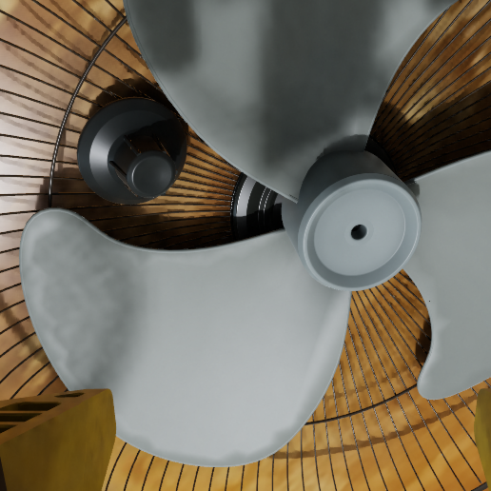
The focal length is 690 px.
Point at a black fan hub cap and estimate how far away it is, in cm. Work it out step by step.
Position in the image: (123, 147)
Endpoints: (77, 150), (187, 150)
Span in the image = 187 - 77 = 110 px
Real span ≈ 5.6 cm
Distance = focal length · real span / span in the image = 690 · 5.6 / 110 = 35.1 cm
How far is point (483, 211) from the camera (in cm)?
39.9
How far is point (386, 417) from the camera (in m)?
0.51
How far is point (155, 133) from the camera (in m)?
0.34
